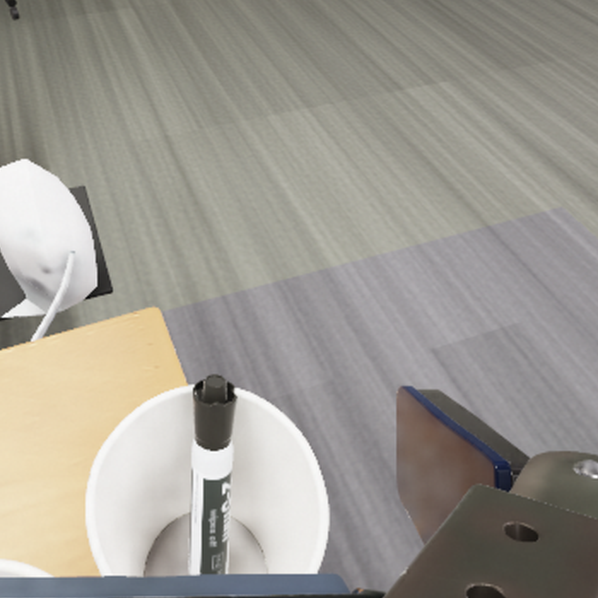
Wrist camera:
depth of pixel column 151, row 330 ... 40.2 cm
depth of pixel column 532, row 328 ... 158.0 cm
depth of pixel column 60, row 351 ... 38.3 cm
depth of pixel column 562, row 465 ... 8.0 cm
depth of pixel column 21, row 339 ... 136.1 cm
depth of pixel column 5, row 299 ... 54.3 cm
